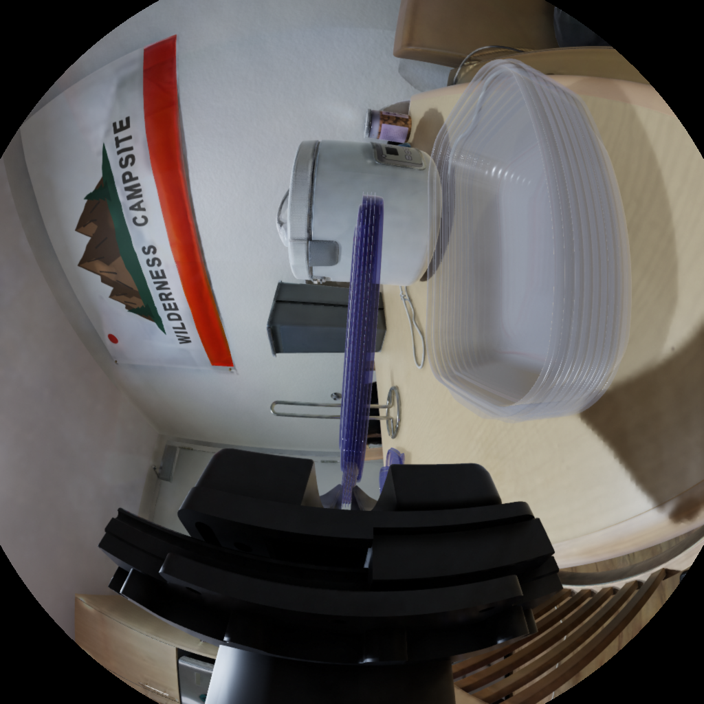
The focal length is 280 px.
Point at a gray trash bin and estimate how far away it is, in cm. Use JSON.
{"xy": [309, 316], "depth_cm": 82.2}
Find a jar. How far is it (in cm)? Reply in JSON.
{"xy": [375, 128], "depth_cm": 52.8}
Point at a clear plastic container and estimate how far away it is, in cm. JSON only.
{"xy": [529, 316], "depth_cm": 15.5}
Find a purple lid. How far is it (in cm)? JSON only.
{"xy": [370, 333], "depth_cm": 14.0}
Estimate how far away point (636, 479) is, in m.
0.083
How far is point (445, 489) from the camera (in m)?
0.041
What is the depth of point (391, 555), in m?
0.030
